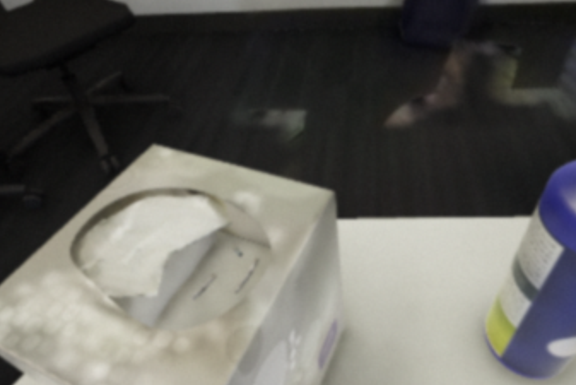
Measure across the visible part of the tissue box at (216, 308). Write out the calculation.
Real size ~ 15.9 cm
Edges: (71, 219), (324, 374)
Apparent size = sqrt((324 - 71)**2 + (374 - 219)**2) = 297 px
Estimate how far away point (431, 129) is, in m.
1.615
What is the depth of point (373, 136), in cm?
161.1
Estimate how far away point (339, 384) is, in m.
0.254
